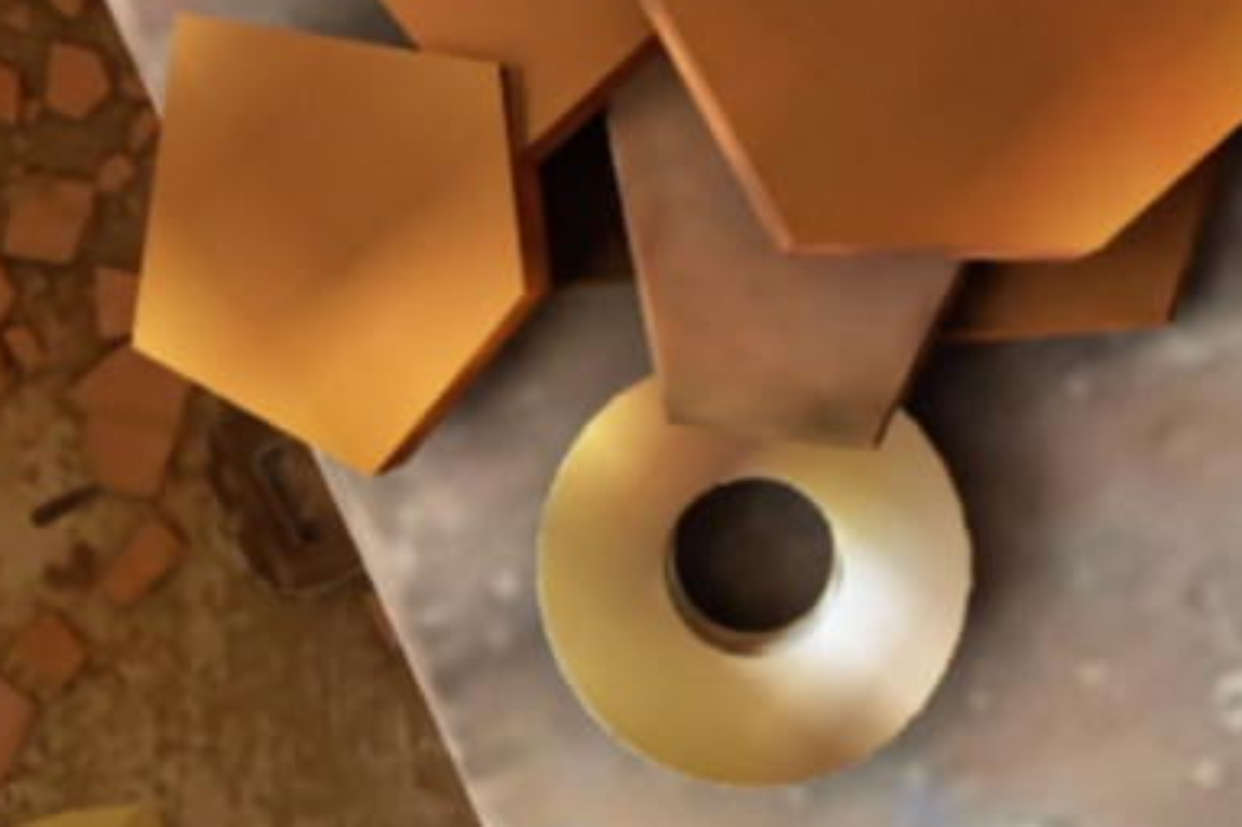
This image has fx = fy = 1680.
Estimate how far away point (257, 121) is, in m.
0.18
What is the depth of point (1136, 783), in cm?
18.6
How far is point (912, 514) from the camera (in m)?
0.17
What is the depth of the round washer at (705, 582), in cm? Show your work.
Real span ≈ 4.5 cm
Opposite edges: (538, 558), (966, 620)
Span in the image = √((966 − 538)² + (620 − 558)²) = 432 px
Distance = focal length × real span ÷ span in the image = 1680 × 4.5 ÷ 432 = 17.5 cm
